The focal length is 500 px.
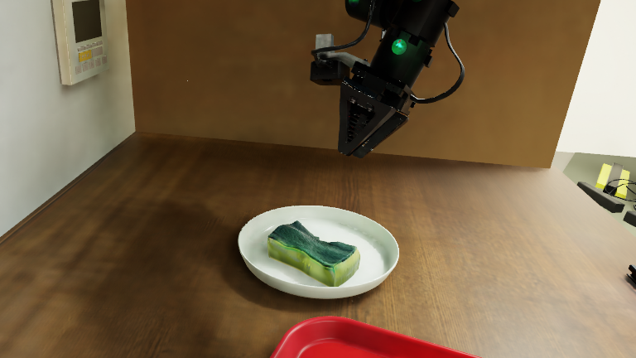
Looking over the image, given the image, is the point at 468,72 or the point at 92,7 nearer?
the point at 92,7

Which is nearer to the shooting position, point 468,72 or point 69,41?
point 69,41

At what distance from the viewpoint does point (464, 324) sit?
19.39 inches

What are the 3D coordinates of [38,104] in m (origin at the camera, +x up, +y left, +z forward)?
(0.092, 0.348, 0.623)

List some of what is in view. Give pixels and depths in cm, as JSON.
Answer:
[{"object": "white plate", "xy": [320, 222], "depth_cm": 65.5}]

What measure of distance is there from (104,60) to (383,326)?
0.575 metres

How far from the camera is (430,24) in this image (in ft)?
1.828

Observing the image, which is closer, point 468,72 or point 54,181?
point 54,181

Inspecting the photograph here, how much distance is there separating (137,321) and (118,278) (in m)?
0.076

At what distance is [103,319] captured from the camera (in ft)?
1.498

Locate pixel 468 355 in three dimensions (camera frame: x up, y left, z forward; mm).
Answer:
(-150, -127, 423)

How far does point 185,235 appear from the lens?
23.87 inches

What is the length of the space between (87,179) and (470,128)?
652 mm

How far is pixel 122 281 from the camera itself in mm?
512

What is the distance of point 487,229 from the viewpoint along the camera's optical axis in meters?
0.687

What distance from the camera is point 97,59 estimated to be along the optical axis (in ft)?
2.406

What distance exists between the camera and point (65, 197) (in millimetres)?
673

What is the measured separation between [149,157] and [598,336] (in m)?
0.681
